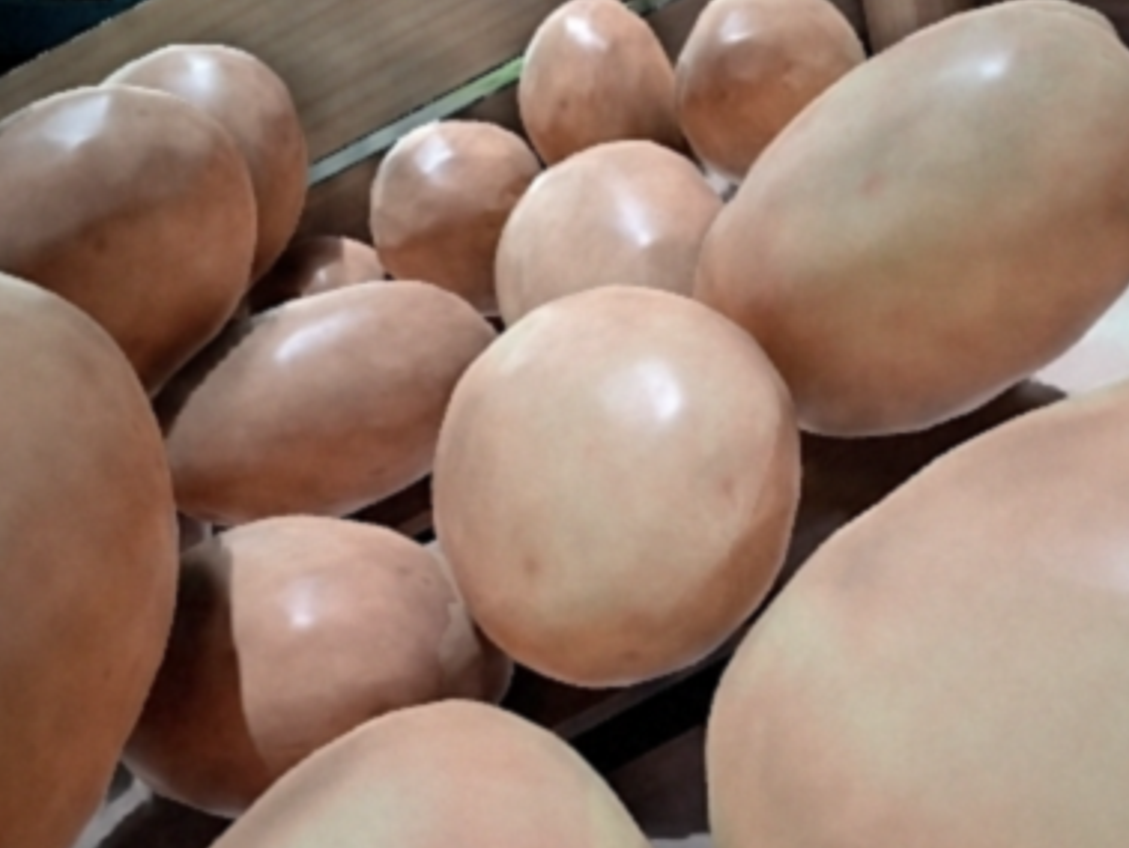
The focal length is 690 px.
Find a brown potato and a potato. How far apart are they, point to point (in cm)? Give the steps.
Brown potato: pixel (957, 276), depth ≈ 8.2 cm
Potato: pixel (610, 571), depth ≈ 7.8 cm
Offset across the image ≈ 5.3 cm
Depth offset = 8.2 - 7.8 = 0.4 cm
Distance = √(offset across the image² + depth offset²) = √(5.3² + 0.4²) = 5.3 cm
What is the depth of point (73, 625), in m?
0.070
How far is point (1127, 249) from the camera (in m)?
0.082
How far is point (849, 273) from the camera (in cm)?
8.7
